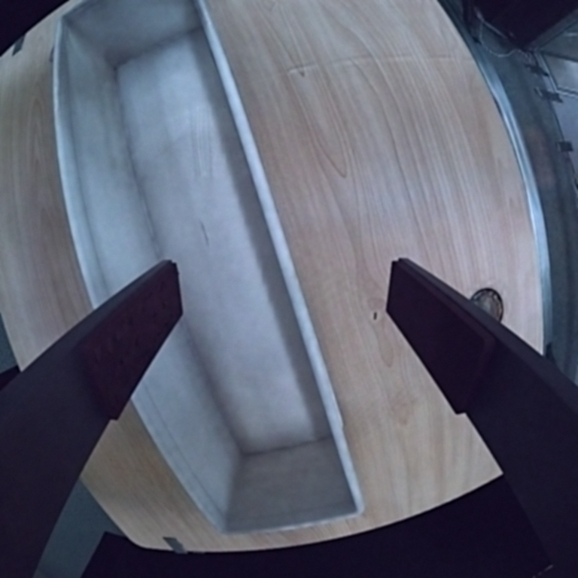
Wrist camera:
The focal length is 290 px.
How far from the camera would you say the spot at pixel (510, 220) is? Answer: About 8.5 in.
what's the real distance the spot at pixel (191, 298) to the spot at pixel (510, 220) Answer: Approximately 11.6 in.
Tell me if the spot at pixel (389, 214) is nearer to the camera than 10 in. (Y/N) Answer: Y.
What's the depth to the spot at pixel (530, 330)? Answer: The camera is 9.1 in from the spot at pixel (530, 330).
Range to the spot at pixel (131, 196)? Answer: Around 7.5 in.
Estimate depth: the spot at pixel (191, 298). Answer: Maybe 8.5 in.
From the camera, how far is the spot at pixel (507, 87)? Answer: It's 29.7 in away.
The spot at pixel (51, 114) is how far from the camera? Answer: Estimated at 7.9 in.
